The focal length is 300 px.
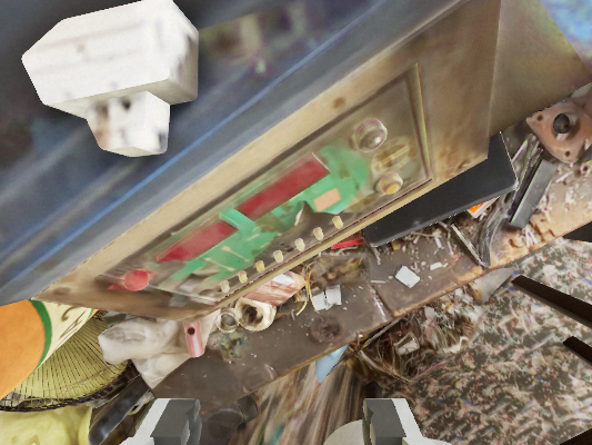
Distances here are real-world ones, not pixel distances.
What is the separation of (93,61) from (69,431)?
845mm

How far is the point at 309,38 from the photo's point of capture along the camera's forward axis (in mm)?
96

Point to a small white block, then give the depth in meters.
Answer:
(410, 280), 0.344 meters

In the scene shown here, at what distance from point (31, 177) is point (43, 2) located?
0.066 metres

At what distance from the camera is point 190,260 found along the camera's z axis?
19.5 centimetres

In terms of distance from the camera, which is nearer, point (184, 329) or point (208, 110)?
point (208, 110)

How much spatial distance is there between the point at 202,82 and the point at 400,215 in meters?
0.271

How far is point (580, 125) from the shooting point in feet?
0.957

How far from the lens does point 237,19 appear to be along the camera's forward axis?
100mm

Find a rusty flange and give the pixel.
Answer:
[573, 146]

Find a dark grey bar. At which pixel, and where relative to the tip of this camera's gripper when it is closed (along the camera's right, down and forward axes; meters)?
(541, 177), offset (0.261, -0.117, 0.196)

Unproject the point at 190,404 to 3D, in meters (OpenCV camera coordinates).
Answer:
(-0.037, 0.063, 0.104)

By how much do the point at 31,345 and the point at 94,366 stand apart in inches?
16.94

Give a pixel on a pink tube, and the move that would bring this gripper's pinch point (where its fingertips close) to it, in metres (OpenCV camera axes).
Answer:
[192,332], offset (-0.117, 0.059, 0.242)

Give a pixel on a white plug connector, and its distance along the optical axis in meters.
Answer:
(117, 79), 0.090 meters

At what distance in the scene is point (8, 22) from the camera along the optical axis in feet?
0.385

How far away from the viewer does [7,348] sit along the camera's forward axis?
21.5 cm

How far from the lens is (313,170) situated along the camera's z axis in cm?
16.6

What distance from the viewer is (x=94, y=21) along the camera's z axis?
0.091 m

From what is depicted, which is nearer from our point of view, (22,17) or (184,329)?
(22,17)

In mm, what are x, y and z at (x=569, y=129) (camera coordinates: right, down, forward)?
(275, -93, 297)
